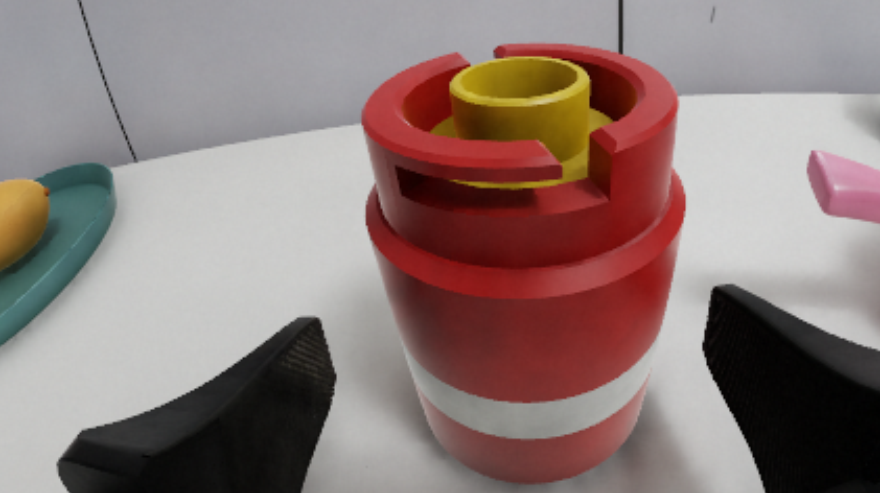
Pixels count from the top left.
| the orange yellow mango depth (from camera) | 20.9 cm. |
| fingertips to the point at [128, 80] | Left by 29.3 cm, up by 5.8 cm, forward by 22.5 cm. |
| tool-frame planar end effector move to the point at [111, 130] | Left by 32.8 cm, up by 1.8 cm. |
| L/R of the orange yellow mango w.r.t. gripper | Left. |
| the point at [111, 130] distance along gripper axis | 23.3 cm. |
